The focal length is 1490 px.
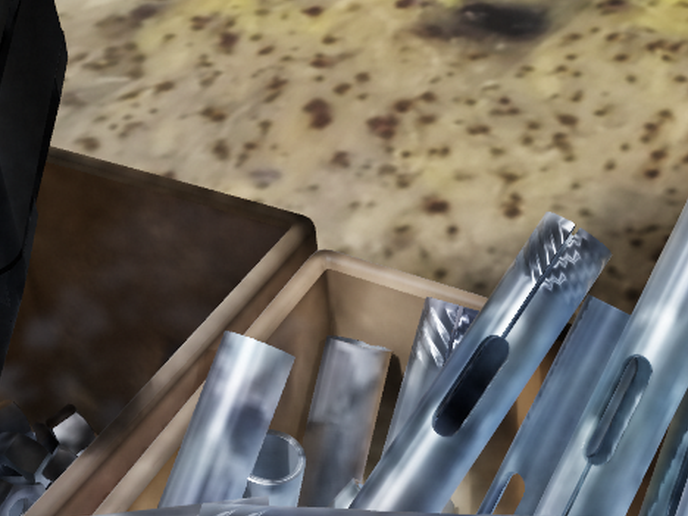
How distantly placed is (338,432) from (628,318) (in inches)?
2.58

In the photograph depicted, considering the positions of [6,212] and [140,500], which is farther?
[140,500]

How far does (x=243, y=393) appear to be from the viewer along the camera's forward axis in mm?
243

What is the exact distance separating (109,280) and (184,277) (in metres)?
0.022

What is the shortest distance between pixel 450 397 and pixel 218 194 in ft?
0.245

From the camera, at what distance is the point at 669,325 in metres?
0.223

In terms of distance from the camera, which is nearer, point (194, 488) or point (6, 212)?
point (6, 212)

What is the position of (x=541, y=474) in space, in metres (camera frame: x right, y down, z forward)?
(0.031, 0.034, 0.234)

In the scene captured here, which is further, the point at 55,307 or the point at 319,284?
the point at 55,307

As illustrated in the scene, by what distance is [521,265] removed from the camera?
0.234 m

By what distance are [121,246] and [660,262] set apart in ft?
0.423

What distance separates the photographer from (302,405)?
284 mm

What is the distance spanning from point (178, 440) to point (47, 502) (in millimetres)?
24

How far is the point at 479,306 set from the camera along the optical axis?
0.264 metres

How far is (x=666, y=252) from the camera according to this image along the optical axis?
22.7 centimetres

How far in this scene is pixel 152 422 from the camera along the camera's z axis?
0.253 meters

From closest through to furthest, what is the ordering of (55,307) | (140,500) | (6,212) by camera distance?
(6,212) < (140,500) < (55,307)

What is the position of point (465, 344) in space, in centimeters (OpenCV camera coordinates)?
(1.9, 1.4, 23.4)

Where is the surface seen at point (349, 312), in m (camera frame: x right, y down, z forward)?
(0.001, 0.010, 0.282)

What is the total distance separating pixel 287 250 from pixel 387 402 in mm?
38

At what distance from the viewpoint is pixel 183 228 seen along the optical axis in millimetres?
301

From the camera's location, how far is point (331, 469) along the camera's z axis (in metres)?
0.274

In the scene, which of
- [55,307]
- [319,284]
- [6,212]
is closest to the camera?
[6,212]
